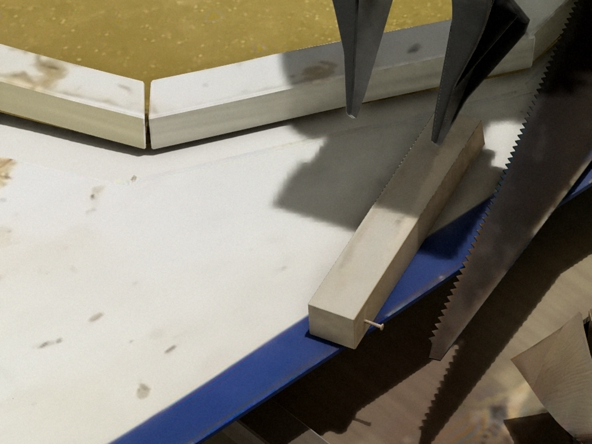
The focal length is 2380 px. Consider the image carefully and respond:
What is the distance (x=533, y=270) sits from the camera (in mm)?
1351

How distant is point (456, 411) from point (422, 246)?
9.1 centimetres

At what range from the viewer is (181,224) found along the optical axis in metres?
1.299

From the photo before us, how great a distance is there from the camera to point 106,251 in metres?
1.288

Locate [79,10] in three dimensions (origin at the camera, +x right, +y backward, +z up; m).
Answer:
(-0.128, -1.411, 0.126)

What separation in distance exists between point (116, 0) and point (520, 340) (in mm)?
320

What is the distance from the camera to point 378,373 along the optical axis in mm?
1303

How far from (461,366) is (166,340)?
0.171 meters

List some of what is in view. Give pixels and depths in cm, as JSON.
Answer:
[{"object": "hand saw", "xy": [516, 204], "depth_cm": 128.3}, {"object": "light wooden block", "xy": [417, 180], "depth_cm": 128.0}]

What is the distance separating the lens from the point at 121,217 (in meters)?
1.305

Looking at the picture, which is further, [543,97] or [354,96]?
[543,97]

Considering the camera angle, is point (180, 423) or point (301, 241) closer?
point (180, 423)

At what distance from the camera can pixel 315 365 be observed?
122.7 centimetres

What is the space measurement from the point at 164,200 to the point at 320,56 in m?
0.123

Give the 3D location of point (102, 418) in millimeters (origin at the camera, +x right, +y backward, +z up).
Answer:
(-98, -1207, -100)

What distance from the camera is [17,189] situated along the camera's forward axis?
4.342ft

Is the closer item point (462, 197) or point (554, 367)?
point (554, 367)

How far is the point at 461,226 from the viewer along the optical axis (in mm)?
1288
